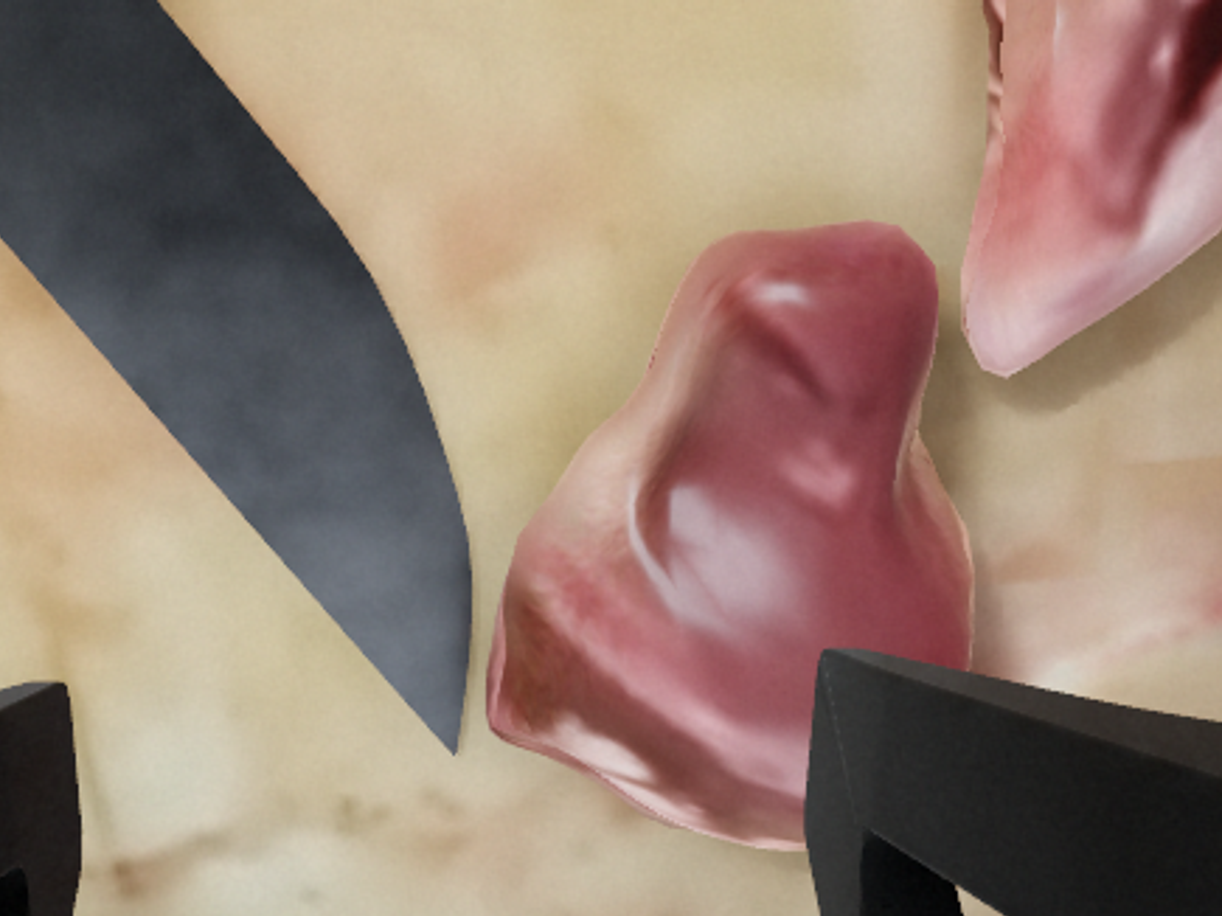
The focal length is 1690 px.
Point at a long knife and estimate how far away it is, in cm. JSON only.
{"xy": [324, 425], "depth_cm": 18.8}
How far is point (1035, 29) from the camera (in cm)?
16.4
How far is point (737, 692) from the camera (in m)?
0.17
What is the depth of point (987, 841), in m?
0.08
